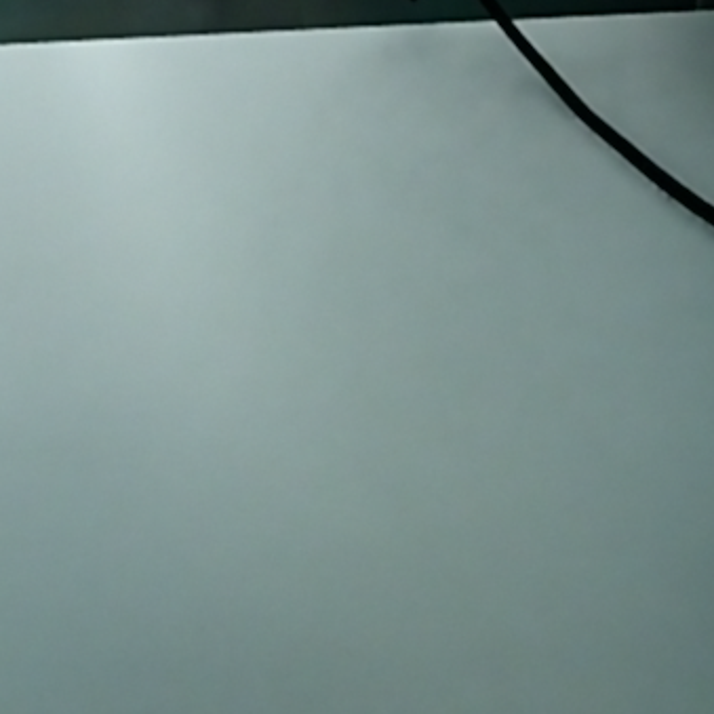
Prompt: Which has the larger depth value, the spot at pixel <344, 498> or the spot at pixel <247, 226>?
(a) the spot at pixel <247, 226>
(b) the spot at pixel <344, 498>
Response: (a) the spot at pixel <247, 226>

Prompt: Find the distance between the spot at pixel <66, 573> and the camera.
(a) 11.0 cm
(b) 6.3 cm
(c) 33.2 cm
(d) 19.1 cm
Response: (c) 33.2 cm

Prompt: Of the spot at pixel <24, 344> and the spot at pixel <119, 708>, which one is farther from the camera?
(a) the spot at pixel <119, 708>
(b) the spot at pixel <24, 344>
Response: (b) the spot at pixel <24, 344>

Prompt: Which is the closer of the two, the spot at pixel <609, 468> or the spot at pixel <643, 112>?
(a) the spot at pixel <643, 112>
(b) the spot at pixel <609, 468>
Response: (b) the spot at pixel <609, 468>

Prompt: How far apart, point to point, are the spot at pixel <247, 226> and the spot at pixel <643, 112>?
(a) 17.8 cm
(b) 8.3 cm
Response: (a) 17.8 cm

